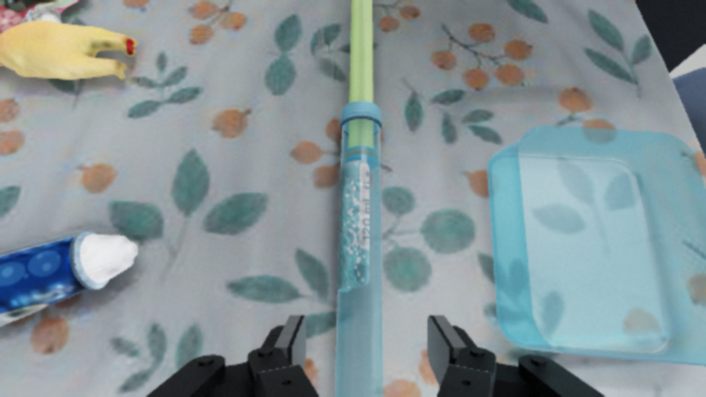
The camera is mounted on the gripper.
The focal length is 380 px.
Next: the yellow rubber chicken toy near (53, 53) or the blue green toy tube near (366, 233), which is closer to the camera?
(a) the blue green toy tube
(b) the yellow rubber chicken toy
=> (a)
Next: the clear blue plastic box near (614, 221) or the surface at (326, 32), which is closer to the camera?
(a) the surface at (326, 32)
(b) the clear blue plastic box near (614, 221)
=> (b)
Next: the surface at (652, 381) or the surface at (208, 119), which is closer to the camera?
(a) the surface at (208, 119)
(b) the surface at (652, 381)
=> (b)
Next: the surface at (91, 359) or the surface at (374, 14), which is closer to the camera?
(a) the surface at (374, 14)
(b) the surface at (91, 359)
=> (b)
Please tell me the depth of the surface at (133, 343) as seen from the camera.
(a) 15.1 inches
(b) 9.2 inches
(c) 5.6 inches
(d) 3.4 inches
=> (b)
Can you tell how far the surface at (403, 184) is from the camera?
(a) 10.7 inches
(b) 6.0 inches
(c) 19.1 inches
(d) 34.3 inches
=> (a)
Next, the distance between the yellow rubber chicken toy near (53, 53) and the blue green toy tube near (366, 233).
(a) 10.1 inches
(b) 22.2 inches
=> (a)
